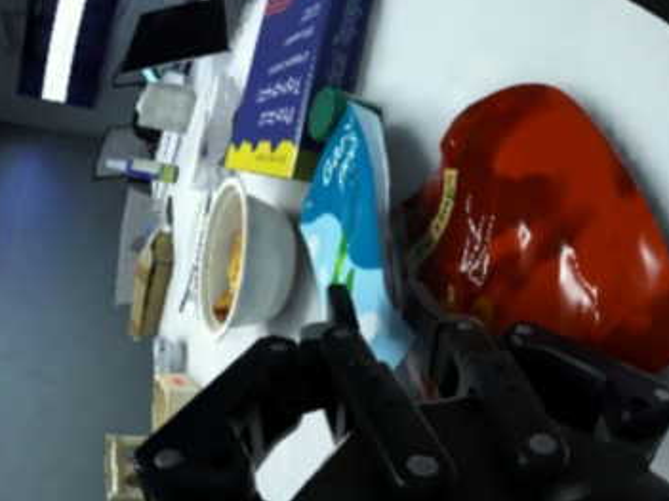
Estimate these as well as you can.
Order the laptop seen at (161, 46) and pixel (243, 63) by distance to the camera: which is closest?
Pixel (243, 63).
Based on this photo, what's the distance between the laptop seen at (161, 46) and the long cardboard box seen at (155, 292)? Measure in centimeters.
56.6 centimeters.
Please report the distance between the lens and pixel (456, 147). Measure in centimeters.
19.8 centimeters.
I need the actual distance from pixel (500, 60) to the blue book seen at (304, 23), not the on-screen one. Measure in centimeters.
19.9 centimeters.
